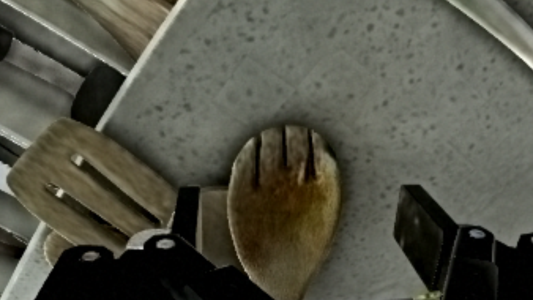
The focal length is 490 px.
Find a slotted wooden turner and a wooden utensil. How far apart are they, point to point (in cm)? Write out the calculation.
Slotted wooden turner: pixel (26, 180), depth ≈ 21.6 cm
Wooden utensil: pixel (286, 256), depth ≈ 25.5 cm
Difference in the image plane ≈ 13.2 cm
Depth difference = 25.5 - 21.6 = 3.9 cm
Straight-line distance = √(difference in the image plane² + depth difference²) = √(13.2² + 3.9²) = 13.8 cm
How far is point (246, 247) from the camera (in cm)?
24.7
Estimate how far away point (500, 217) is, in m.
0.266
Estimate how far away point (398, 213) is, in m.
0.166
